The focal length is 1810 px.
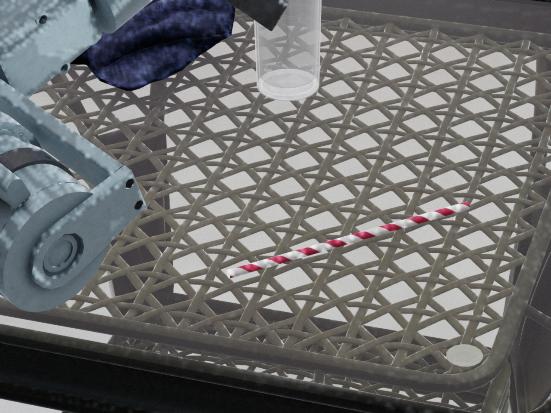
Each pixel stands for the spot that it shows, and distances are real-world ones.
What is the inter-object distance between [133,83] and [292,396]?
451 mm

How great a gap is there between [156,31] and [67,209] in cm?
79.3

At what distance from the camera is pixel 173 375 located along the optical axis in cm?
125.6

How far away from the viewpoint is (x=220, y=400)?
1264 millimetres

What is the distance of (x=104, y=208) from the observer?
86.3 centimetres

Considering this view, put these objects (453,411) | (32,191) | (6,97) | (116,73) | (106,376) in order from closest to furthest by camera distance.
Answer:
(32,191) → (6,97) → (453,411) → (106,376) → (116,73)

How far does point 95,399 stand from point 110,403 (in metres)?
0.012

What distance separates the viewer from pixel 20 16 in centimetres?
93.5

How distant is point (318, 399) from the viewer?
4.015 ft

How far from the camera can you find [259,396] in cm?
124.9

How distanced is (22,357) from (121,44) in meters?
0.407

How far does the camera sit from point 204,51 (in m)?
1.639

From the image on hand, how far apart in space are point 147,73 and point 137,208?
729mm

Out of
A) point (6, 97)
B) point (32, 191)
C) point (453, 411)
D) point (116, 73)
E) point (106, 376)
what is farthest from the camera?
point (116, 73)

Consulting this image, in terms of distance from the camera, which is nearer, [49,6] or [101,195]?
[101,195]

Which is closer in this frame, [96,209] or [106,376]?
[96,209]

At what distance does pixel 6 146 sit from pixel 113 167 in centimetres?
5.2

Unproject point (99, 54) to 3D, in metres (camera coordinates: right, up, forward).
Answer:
(-0.158, 0.136, 1.624)

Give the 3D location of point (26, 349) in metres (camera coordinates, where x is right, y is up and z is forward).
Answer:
(-0.178, -0.103, 1.298)

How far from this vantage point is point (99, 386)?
129.4 centimetres

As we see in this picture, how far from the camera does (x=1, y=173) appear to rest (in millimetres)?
830

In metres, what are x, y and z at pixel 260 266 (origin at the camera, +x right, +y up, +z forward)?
(-0.011, -0.045, 1.351)
